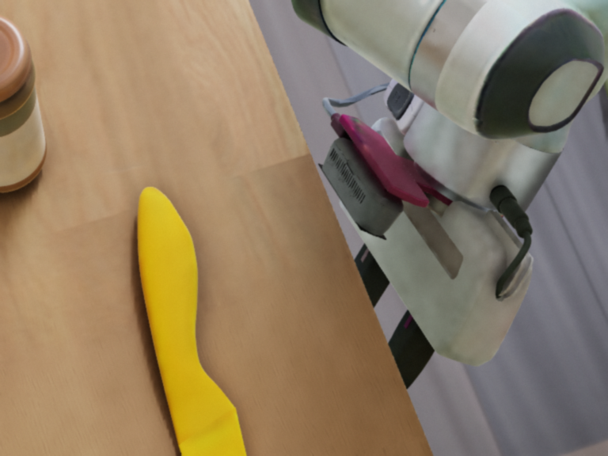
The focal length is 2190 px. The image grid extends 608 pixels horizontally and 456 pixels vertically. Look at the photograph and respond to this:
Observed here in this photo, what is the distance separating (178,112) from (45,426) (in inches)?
7.42

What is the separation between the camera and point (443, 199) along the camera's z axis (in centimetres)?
133.3

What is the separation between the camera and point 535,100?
1.215 meters

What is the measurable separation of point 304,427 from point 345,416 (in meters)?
0.022

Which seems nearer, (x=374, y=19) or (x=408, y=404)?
(x=408, y=404)

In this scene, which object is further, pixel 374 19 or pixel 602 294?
pixel 602 294

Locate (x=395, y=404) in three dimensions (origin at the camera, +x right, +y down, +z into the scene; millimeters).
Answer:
(46, 88, 1097)

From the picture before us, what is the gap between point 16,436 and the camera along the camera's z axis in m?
1.086

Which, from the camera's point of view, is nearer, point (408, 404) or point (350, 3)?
point (408, 404)

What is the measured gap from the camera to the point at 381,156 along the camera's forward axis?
133.7 cm

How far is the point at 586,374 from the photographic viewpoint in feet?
6.944

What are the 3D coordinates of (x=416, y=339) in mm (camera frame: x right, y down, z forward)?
(69, 68, 1344)

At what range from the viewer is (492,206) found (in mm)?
1320

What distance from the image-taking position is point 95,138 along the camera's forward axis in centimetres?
115.8

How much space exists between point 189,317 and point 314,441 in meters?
0.088

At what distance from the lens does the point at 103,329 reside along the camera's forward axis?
111.1 cm

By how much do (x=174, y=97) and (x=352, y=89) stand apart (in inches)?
42.78

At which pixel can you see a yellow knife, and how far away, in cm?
(169,322), 109.7 cm
